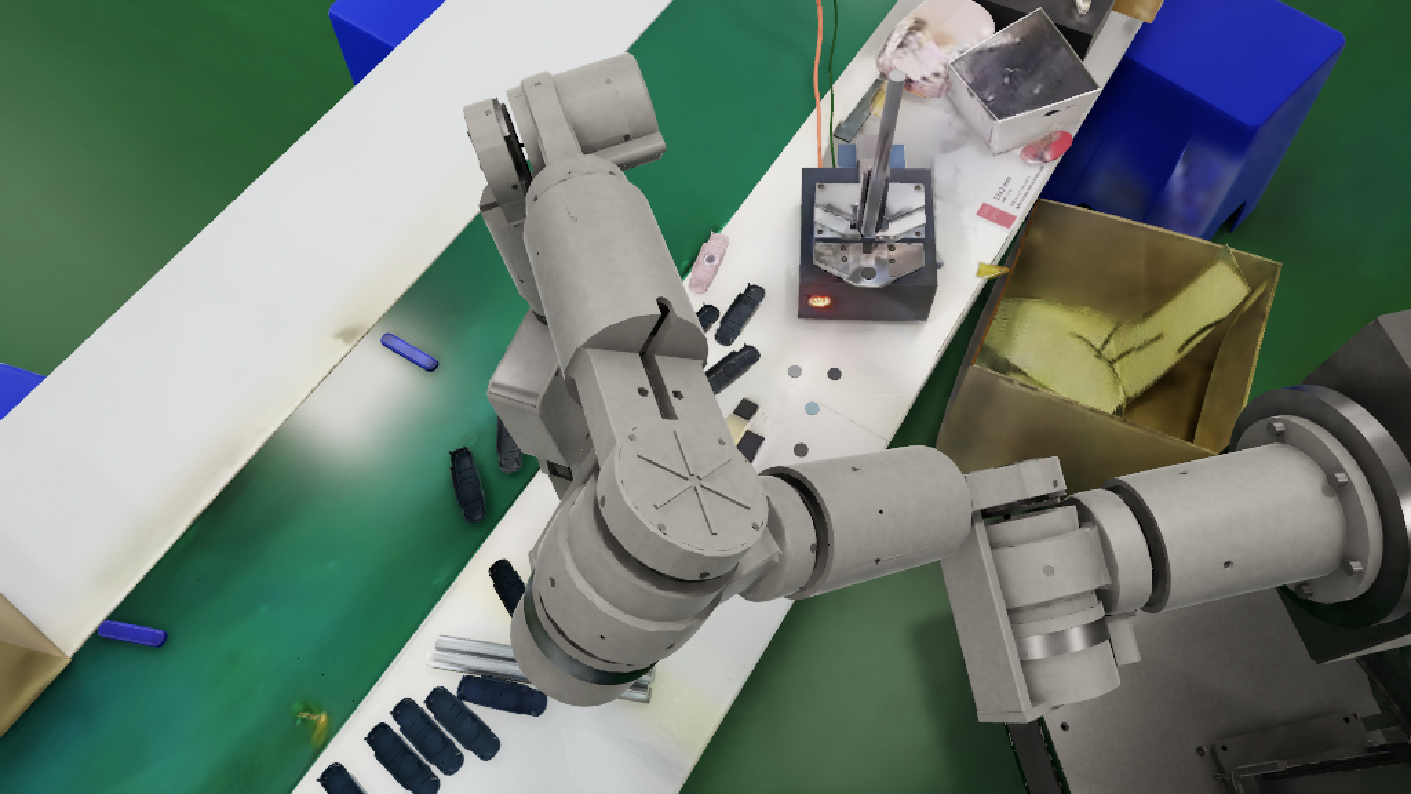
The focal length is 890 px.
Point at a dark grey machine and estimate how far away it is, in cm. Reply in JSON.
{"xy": [870, 172], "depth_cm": 90.7}
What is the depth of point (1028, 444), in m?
1.453
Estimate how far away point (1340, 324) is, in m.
1.742
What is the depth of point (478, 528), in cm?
95.3
